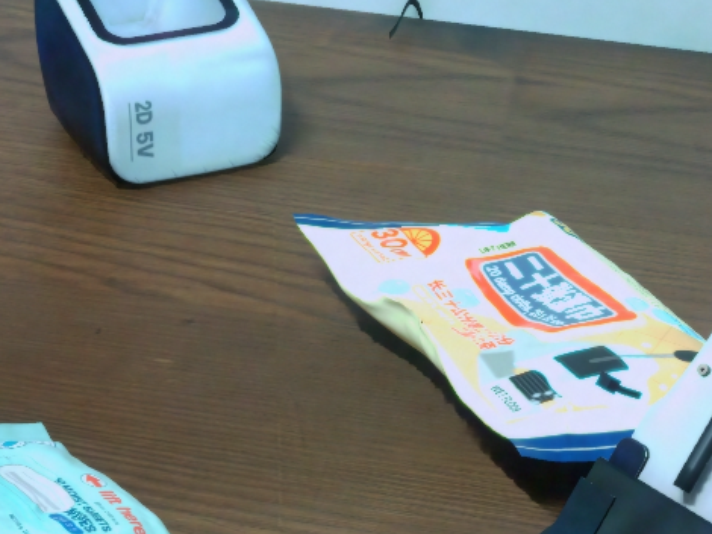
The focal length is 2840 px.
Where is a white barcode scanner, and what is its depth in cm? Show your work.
Position in the image: (188, 72)
Endpoints: (40, 66), (263, 29)
Size in pixels = √((263 - 40)² + (66 - 29)²) = 226 px
True size ≈ 11.1 cm
Distance = focal length · true size / size in pixels = 2840 · 11.1 / 226 = 139.5 cm
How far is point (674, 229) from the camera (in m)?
1.316
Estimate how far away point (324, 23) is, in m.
1.526
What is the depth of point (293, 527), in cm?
106.8
